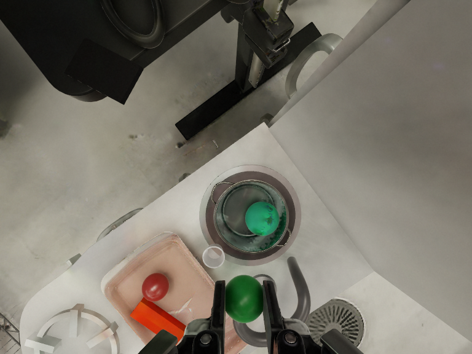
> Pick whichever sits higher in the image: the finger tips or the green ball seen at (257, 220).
The green ball seen at (257, 220) is higher in the image.
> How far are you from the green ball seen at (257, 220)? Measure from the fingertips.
roughly 22.8 cm
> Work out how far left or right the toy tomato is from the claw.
12.1 cm left to line up with the toy tomato.
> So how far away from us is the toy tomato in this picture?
I'd say 34.0 cm.
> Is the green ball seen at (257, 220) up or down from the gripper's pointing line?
For pointing at the green ball seen at (257, 220), the required vertical shift in the gripper's own frame is down.
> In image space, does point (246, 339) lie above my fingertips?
No.
